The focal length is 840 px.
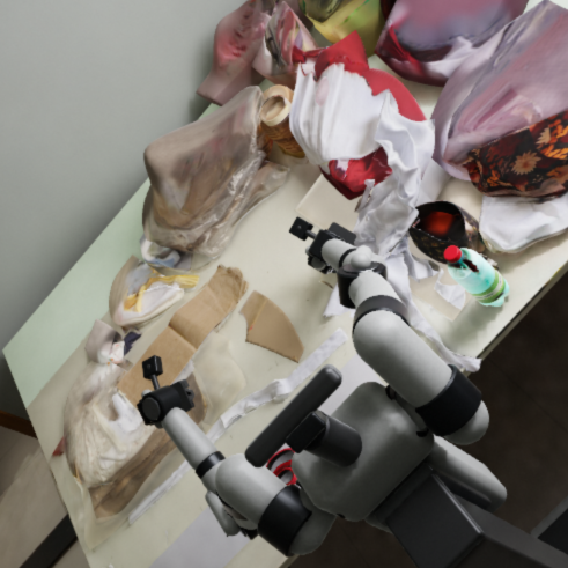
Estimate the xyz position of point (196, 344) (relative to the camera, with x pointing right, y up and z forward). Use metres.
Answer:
(-0.225, -0.154, 2.145)

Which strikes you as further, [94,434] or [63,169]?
[63,169]

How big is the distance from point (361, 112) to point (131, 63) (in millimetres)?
831

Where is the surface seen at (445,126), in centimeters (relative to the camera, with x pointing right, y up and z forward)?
(35.1, 34.1, 181.4)

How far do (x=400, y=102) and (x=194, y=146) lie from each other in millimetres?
567

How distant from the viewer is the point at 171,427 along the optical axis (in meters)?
1.653

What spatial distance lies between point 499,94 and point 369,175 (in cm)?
34.0

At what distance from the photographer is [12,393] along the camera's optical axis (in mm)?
2928

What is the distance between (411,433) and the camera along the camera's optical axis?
1244mm

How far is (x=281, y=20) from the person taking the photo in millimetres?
2259

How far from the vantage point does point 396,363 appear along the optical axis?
3.947 ft

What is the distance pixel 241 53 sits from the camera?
2414mm

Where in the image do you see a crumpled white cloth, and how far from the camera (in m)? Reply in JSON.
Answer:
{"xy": [417, 167], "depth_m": 1.770}

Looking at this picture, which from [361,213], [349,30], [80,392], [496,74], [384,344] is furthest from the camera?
[80,392]

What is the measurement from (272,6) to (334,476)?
1583mm

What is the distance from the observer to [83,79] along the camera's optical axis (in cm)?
241.1

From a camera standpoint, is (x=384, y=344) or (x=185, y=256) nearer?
(x=384, y=344)

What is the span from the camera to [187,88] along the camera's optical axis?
8.467ft
